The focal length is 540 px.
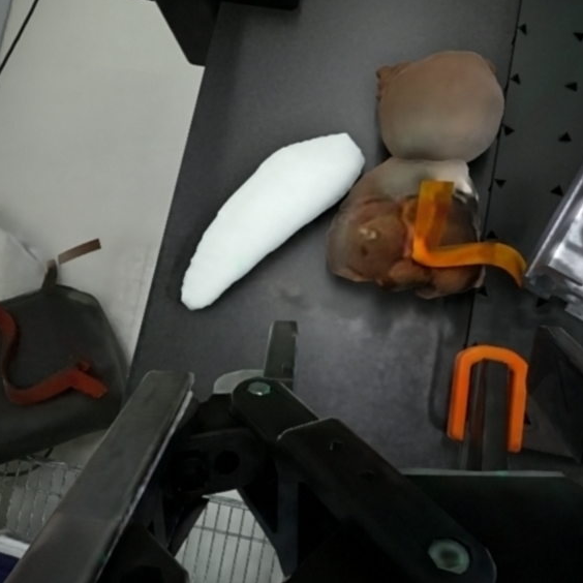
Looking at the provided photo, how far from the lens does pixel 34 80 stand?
45.67 inches

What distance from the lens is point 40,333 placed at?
3.081 ft

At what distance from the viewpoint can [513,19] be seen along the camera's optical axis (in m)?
0.27

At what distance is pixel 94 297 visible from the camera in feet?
3.46

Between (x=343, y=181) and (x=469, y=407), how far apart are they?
11.2 cm

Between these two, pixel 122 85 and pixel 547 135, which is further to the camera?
pixel 122 85

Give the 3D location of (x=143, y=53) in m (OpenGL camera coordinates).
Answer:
(-0.307, 0.494, -1.140)

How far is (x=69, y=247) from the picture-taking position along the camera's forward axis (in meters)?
1.10

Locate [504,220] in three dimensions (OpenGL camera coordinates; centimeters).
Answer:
(9.5, 3.2, -24.0)

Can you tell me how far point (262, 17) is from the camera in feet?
0.92

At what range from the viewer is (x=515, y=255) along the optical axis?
0.714 feet

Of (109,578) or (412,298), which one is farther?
(412,298)

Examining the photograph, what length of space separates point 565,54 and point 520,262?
107 mm

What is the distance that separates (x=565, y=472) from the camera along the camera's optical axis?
0.23 metres

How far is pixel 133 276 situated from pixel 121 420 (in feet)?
3.33

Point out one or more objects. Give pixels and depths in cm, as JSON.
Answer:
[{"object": "plush bear", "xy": [400, 212], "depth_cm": 22.7}, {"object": "white radish", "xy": [288, 174], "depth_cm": 24.4}]

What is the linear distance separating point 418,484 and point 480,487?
0.01 metres

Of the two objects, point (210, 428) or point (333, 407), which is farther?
point (333, 407)
